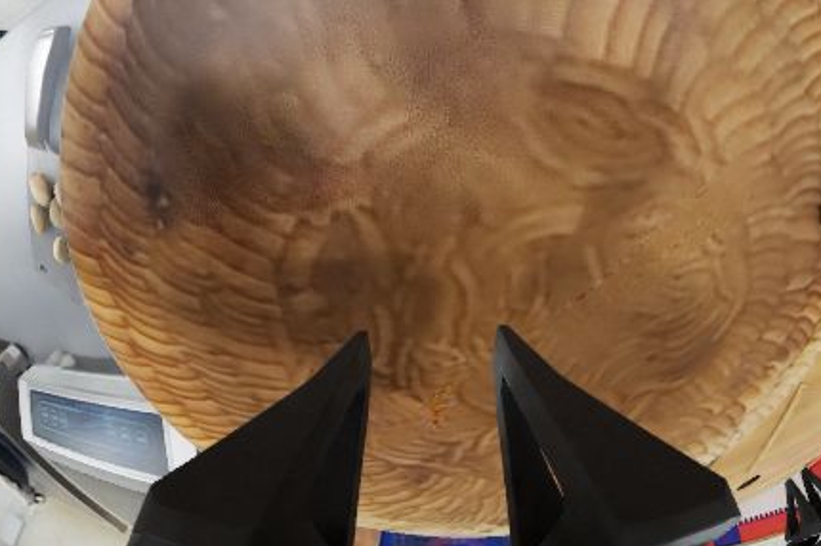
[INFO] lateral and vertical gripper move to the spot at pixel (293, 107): Left 4.5 cm / up 6.1 cm
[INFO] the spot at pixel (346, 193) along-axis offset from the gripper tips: 4.0 cm
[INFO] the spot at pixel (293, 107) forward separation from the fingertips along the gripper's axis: 4.1 cm
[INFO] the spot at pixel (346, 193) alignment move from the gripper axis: Left 2.9 cm / up 3.1 cm
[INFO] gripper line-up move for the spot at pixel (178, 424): Left 17.1 cm / down 12.6 cm
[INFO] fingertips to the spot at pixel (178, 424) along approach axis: 3.9 cm
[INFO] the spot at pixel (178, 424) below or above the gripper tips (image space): Below
